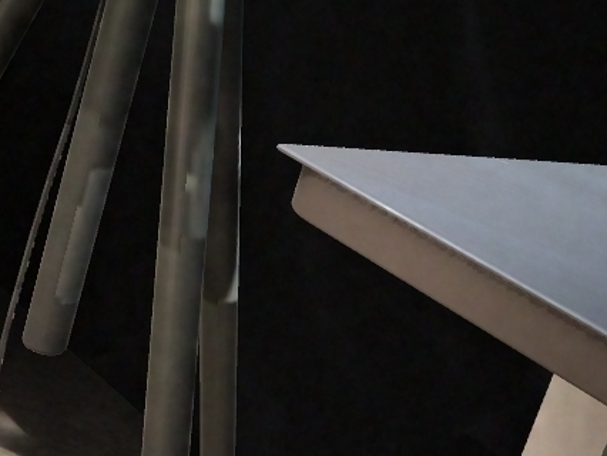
- Need the farther of the surface at <218, 366> and the surface at <572, 201> from the camera. Return JSON.
- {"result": "surface at <218, 366>"}
- Pick the nearer of the surface at <124, 83> and the surface at <80, 431>. Return JSON.
- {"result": "surface at <124, 83>"}
- From the camera's point of view, is the surface at <438, 235> or the light stand at <193, 156> farther away? Return JSON.
- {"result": "light stand at <193, 156>"}
- How far from the camera would you say the surface at <109, 147> is, in centimetres? Return JSON.
- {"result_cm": 71.2}
